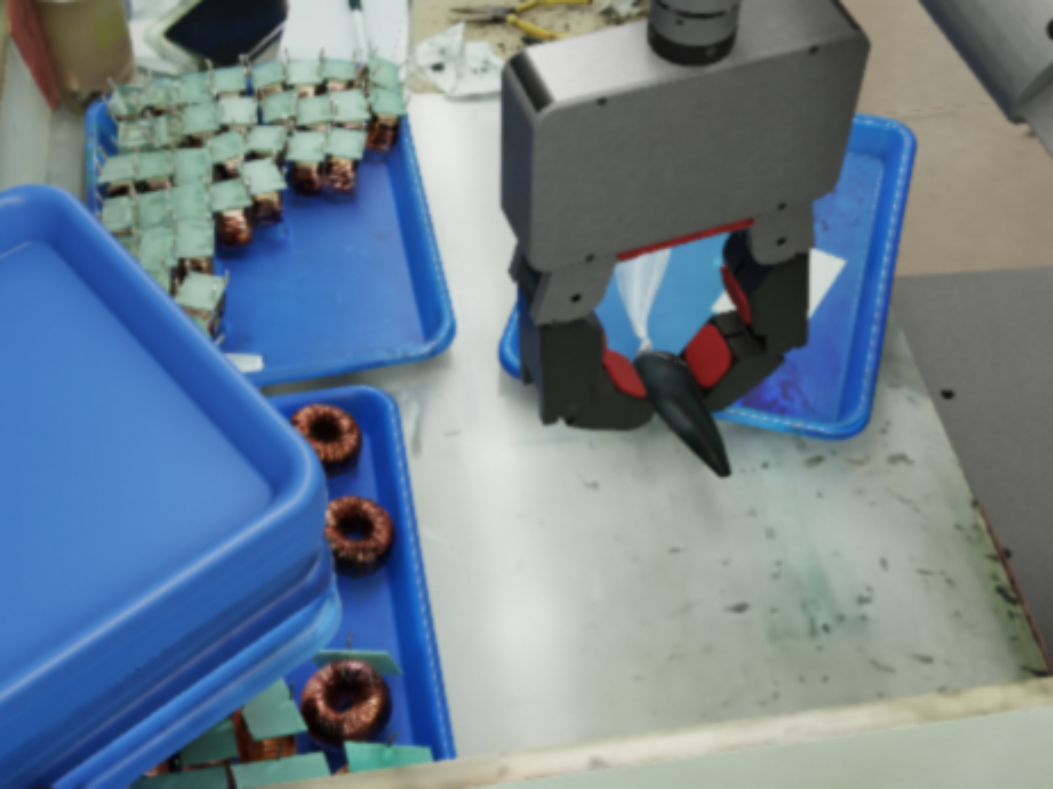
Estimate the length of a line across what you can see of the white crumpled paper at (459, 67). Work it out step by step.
Physical size ≈ 5.5 cm
Opposite edges: (438, 86), (487, 43)
Size in the image = √((487 − 438)² + (86 − 43)²) = 65 px
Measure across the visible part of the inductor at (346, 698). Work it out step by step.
Physical size ≈ 5.7 cm
Opposite edges: (332, 752), (360, 652)
Size in the image = √((360 − 332)² + (752 − 652)²) = 104 px
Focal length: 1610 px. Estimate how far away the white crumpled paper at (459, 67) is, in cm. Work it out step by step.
Depth = focal length × physical size / size in the image = 1610 × 5.5 / 65 = 136.2 cm
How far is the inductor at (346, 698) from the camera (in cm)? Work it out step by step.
Depth = focal length × physical size / size in the image = 1610 × 5.7 / 104 = 88.2 cm
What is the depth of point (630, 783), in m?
0.780
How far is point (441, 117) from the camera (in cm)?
129.5
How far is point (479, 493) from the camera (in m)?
1.035
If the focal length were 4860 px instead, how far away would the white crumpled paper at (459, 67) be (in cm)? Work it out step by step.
Depth = focal length × physical size / size in the image = 4860 × 5.5 / 65 = 411.2 cm
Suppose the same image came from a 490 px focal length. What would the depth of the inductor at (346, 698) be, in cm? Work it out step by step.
Depth = focal length × physical size / size in the image = 490 × 5.7 / 104 = 26.9 cm
